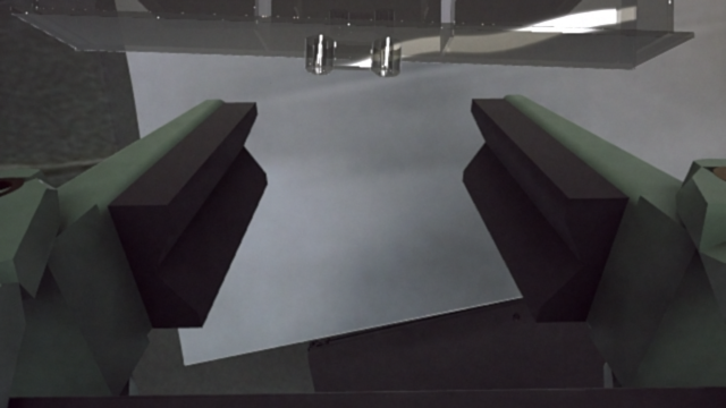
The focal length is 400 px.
Operator: Between the surface at (42, 67) and the surface at (419, 338), what's closest to the camera?
Robot: The surface at (419, 338) is nearer the lens.
Operator: Is the surface at (172, 266) farther from the camera than the surface at (8, 9)? Yes or no?
Robot: no
Operator: What's the distance from my viewpoint to the surface at (90, 285)?
Robot: Roughly 0.047 m from the viewpoint.
Operator: What is the range offset of the surface at (513, 384) behind the surface at (242, 163)?
Robot: Close to 0.402 m.
Operator: need distance the surface at (90, 285) to the surface at (419, 338)
Robot: About 0.488 m apart.
